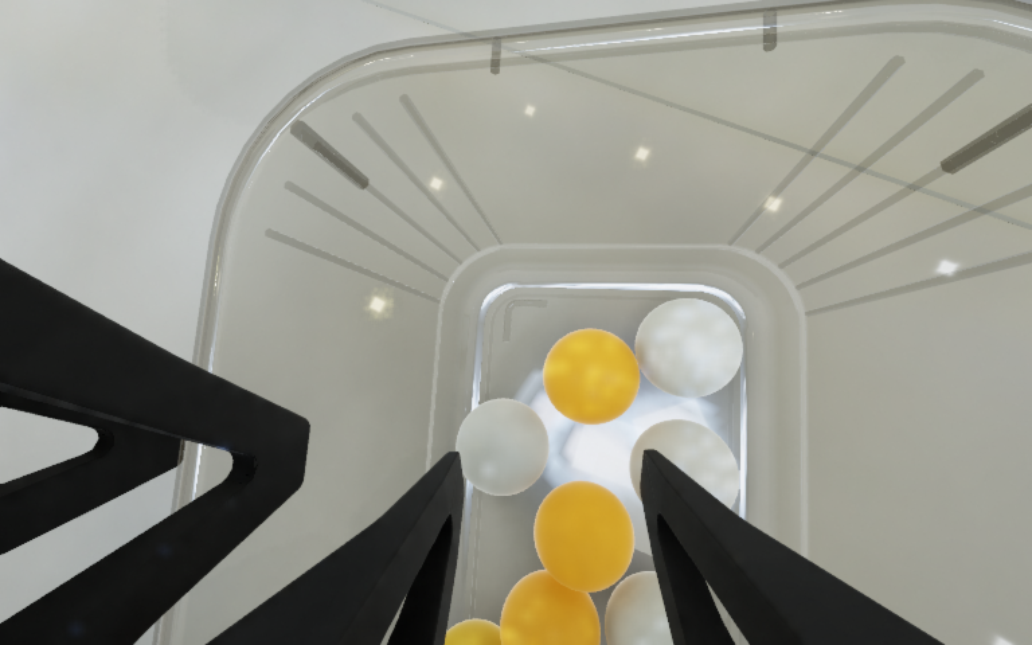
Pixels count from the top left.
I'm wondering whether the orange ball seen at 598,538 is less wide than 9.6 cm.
Yes.
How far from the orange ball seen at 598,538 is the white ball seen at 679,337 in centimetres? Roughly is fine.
8
